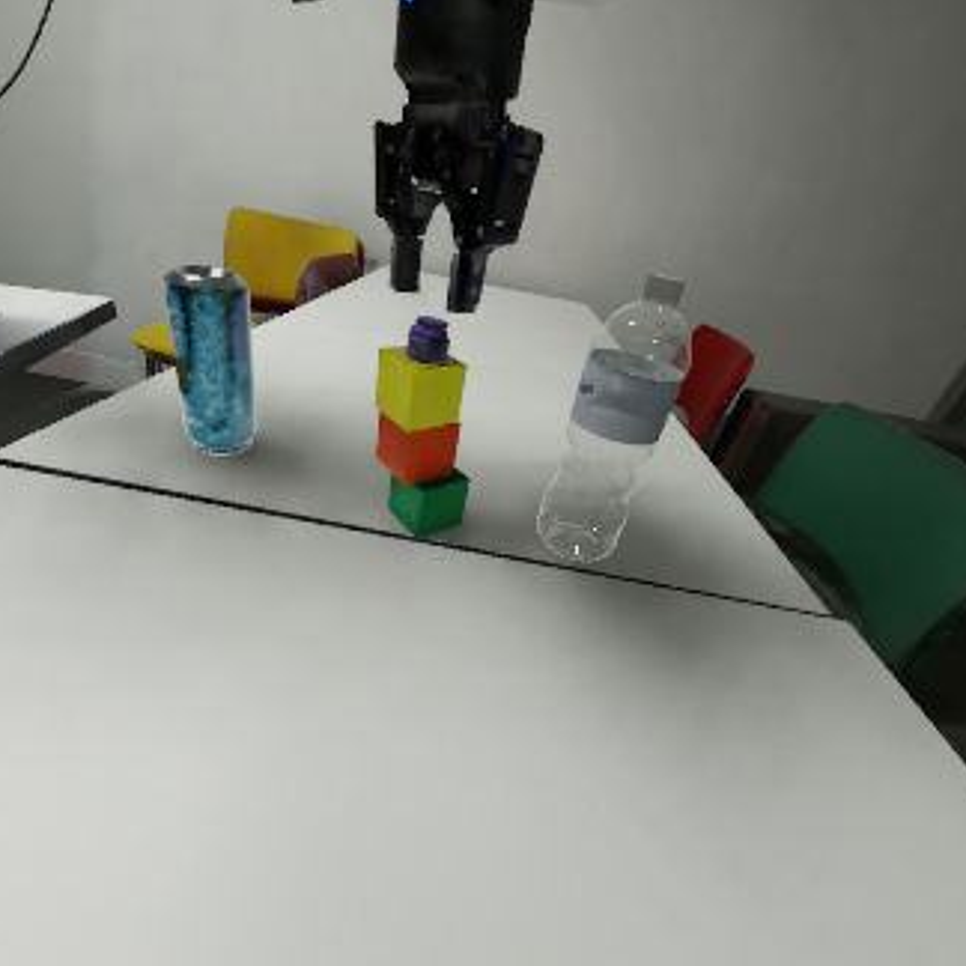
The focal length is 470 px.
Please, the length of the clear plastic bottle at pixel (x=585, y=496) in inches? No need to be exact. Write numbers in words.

nine inches

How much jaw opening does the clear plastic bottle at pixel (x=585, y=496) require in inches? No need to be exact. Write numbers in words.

three inches

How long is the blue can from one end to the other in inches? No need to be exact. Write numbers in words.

seven inches

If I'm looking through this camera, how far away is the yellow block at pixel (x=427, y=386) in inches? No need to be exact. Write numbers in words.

thirteen inches

